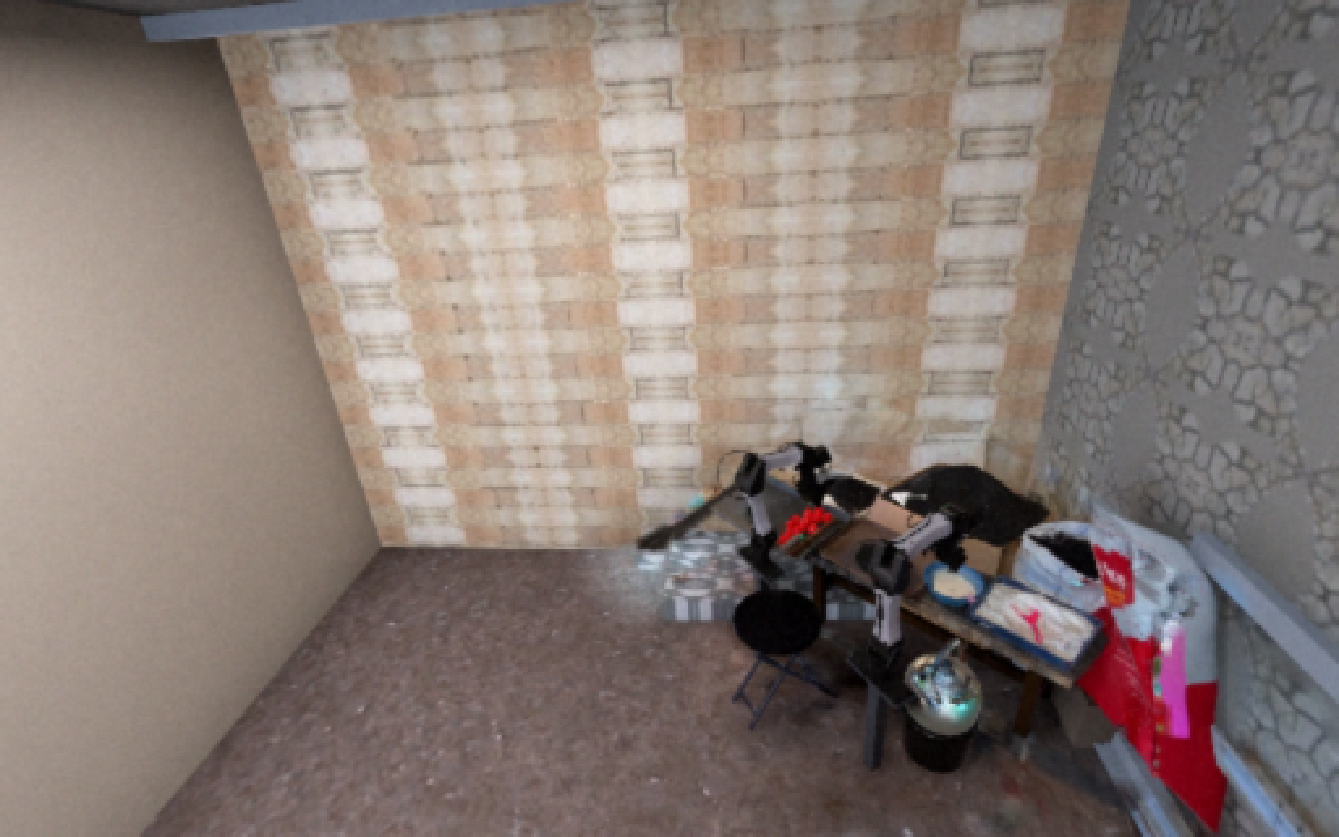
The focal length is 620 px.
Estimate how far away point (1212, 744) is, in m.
1.62
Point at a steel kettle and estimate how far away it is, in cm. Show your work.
Pixel: (953, 694)
Endpoints: (942, 657), (942, 734)
Apparent span = 734 − 657 = 77 px
Actual span ≈ 22.8 cm
Distance = focal length × actual span ÷ apparent span = 620 × 22.8 ÷ 77 = 183.6 cm
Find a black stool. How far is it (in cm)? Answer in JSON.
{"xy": [757, 618], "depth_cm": 216.0}
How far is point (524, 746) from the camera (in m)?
2.22
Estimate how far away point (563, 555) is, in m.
3.20
